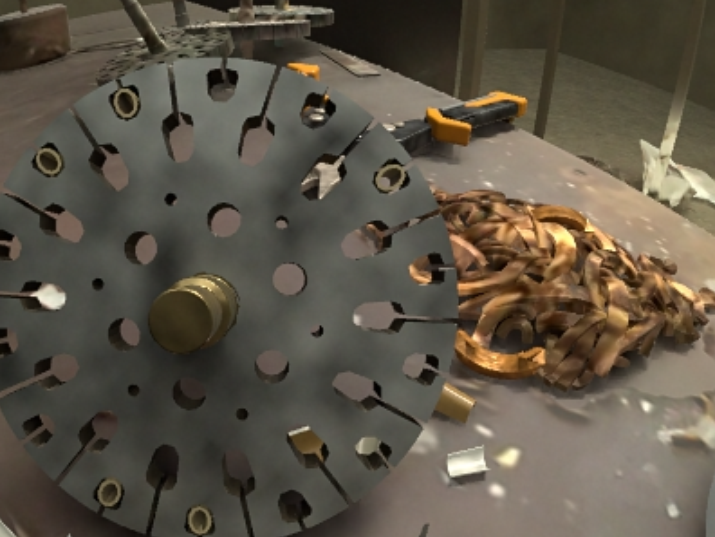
1. is the camera less than 50 mm away from the grey slotted stator disc at (226, 311)
Return a boolean.
False
2. What distance is pixel (302, 328) from the camera at? Use millimetres.
133 mm
3. What's the distance from my viewpoint to pixel (76, 252)? Use millimetres.
124 mm
4. Which sits in front relative to the camera, pixel (170, 389) or pixel (472, 416)?
Pixel (170, 389)
5. Guess how far pixel (134, 351) is from the lens. Use millimetres.
126 mm
6. Depth-wise, pixel (679, 263) or pixel (204, 102): which comes first?
Pixel (204, 102)
